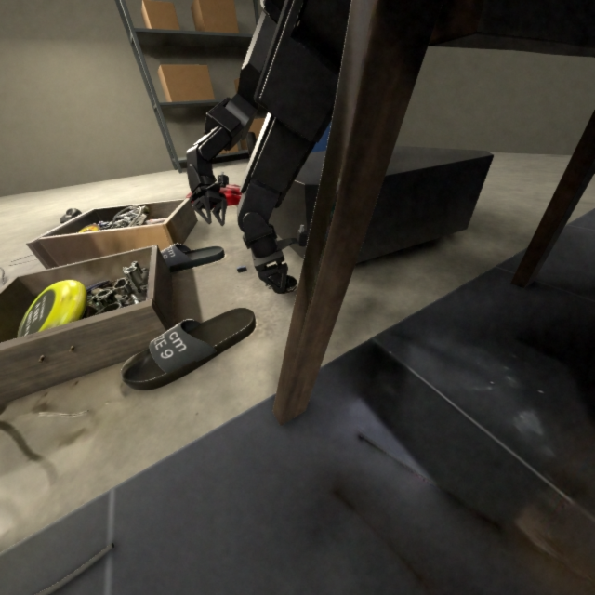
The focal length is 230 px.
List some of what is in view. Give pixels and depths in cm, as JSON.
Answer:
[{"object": "black slipper", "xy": [210, 340], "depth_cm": 48.3}, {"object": "wooden furniture", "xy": [394, 30], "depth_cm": 13.7}, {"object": "grey cable", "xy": [100, 553], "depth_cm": 24.7}, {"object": "grey metal scrap", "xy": [109, 297], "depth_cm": 54.2}]

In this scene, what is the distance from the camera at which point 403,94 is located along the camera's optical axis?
0.162 m

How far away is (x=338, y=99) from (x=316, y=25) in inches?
6.95

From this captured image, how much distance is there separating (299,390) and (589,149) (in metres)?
0.582

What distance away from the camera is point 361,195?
190 millimetres

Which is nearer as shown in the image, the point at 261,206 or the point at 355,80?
the point at 355,80

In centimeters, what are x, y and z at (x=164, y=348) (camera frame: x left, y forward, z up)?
(24.0, 42.2, -9.1)

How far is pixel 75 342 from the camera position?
0.422m

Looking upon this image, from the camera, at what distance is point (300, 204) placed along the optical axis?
585 millimetres

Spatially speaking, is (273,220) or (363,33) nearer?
(363,33)

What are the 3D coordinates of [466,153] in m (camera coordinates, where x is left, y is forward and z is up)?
(-0.493, 0.685, 0.419)

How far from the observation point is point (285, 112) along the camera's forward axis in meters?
0.313

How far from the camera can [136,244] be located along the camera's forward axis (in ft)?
2.826

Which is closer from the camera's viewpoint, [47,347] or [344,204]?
[344,204]

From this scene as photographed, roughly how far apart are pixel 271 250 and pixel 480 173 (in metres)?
0.636

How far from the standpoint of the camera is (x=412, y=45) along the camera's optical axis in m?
0.147

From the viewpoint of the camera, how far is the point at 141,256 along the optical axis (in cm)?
67.8

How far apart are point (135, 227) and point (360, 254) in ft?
2.562
